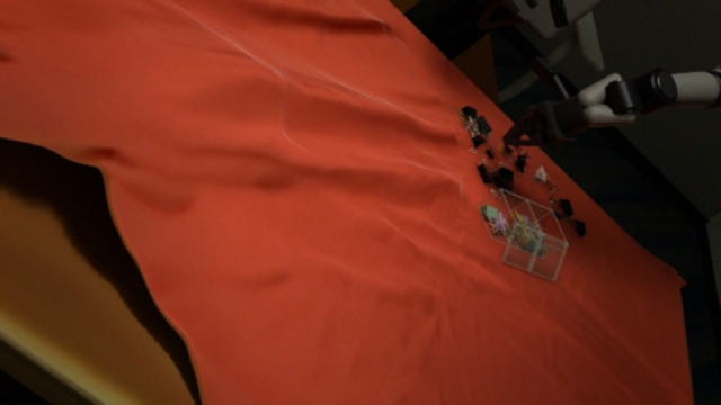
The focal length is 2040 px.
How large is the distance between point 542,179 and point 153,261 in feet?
4.214

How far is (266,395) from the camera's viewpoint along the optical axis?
2471 mm

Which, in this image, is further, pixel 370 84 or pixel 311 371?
pixel 370 84

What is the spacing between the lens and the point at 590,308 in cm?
342.5

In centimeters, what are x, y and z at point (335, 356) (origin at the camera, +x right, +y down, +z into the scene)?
(-3.3, 20.0, 265.7)

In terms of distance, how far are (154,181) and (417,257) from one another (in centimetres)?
64.1

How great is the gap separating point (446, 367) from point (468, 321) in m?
0.156

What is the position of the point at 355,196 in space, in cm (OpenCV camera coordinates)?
(-0.7, -0.9, 294.0)

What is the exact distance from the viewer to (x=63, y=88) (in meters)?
2.404

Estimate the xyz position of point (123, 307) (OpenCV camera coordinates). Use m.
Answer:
(-0.272, 0.121, 2.342)

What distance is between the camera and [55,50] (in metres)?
2.453

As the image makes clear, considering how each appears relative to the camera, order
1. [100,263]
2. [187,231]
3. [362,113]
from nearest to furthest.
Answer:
[100,263] → [187,231] → [362,113]

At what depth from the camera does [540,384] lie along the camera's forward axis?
3.098 metres

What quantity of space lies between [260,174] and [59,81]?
15.00 inches

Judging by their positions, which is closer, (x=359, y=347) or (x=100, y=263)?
(x=100, y=263)

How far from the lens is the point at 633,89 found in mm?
3292

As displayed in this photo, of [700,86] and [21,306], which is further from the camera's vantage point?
[700,86]

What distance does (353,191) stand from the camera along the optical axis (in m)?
2.937

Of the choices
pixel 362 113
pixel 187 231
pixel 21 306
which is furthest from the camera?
pixel 362 113

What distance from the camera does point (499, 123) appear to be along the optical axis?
358.6 cm

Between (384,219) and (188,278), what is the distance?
57.3cm

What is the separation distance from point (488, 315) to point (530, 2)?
1.841 feet

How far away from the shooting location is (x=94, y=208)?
95.02 inches
